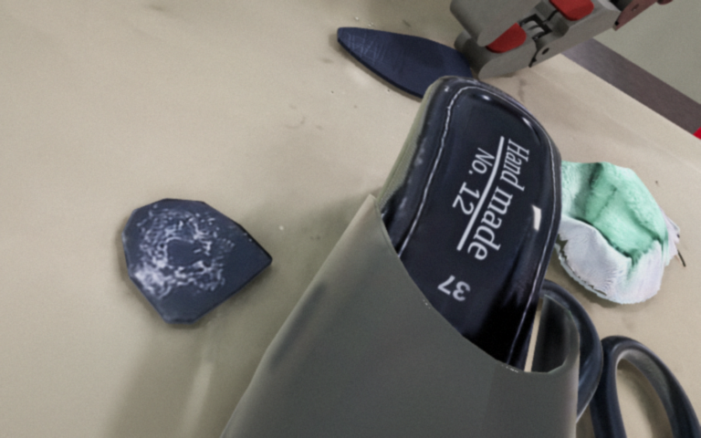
Range to the point at (542, 55)? 11.4 inches.
the black heeled sandal at (430, 324) or the point at (604, 18) nearer to camera The black heeled sandal at (430, 324).
Verify: the point at (608, 429) has smaller depth from the camera than the point at (545, 403). No.
What's nearer the camera in this picture, the point at (389, 422) or the point at (476, 20)? The point at (389, 422).
how about the point at (439, 351), is it farther than 2 inches from the camera Yes.
Can you estimate how far the point at (439, 351) is from the black heeled sandal at (430, 324)? 0.2 inches.
